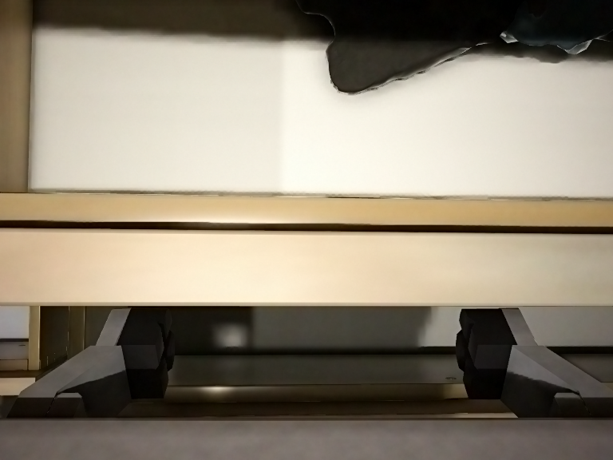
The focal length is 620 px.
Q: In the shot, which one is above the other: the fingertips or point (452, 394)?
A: the fingertips
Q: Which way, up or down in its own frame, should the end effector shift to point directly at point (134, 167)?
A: down
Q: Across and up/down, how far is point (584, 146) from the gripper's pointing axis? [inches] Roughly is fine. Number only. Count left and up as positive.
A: (-6, -1)
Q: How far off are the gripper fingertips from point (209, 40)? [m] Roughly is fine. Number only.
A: 0.21
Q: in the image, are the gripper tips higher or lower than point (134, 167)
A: lower
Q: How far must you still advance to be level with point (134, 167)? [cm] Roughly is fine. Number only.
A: 16
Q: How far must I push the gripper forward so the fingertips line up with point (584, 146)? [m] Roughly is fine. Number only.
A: 0.18
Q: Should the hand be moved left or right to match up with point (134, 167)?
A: left
